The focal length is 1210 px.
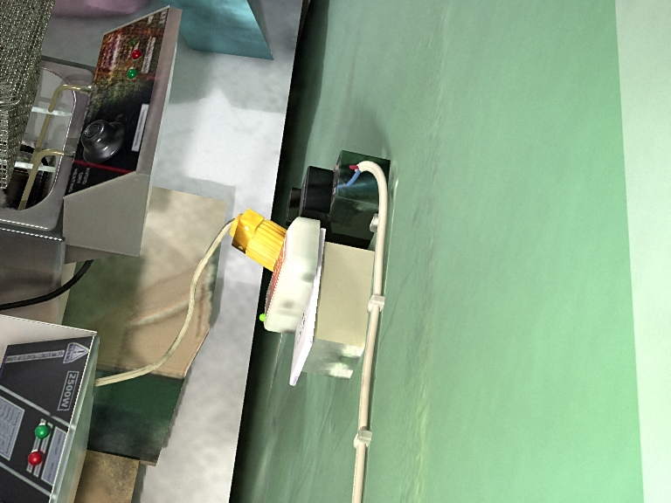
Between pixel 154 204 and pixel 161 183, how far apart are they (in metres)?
0.155

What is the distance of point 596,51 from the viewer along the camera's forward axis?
0.541 m

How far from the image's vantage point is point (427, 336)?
75.2cm

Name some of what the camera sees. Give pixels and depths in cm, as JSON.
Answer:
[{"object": "wire fry basket", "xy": [22, 94], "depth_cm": 121.8}, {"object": "black power cord", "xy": [46, 299], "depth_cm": 137.1}]

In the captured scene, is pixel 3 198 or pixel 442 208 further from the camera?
pixel 3 198

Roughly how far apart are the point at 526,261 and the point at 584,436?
0.466 feet

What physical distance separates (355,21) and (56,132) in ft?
1.421

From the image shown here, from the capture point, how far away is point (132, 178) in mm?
1222

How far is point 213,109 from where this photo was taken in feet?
6.225

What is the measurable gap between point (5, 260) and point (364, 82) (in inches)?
17.68

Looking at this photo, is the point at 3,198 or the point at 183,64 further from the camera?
the point at 183,64

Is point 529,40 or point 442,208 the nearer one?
point 529,40

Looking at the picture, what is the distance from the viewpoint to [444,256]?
2.482ft

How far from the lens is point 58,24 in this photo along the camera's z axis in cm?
192.8

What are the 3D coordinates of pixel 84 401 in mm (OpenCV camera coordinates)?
(-232, 138, 1116)

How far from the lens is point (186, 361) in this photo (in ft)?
4.949

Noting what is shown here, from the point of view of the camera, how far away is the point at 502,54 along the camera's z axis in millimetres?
722

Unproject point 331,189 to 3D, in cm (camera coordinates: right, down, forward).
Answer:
(-0.3, -5.5, 106.0)
